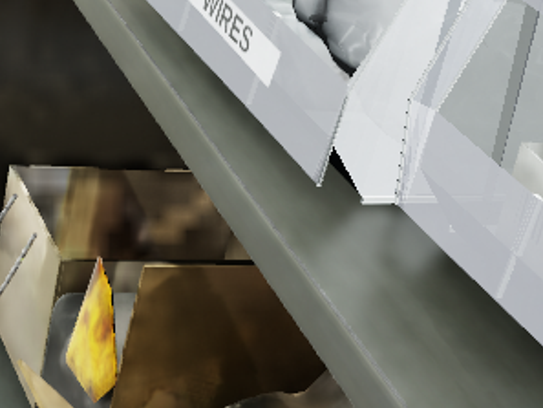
Of the spot at [26, 183] and the spot at [216, 291], is the latter farther from the camera? No
Are the camera and the spot at [300, 361] more than 170 cm apart? No
What margin of depth does the spot at [209, 262] have over the spot at [478, 289]? My estimate is 55 cm.
Camera-to-spot at [75, 326] range? Close to 120 cm.
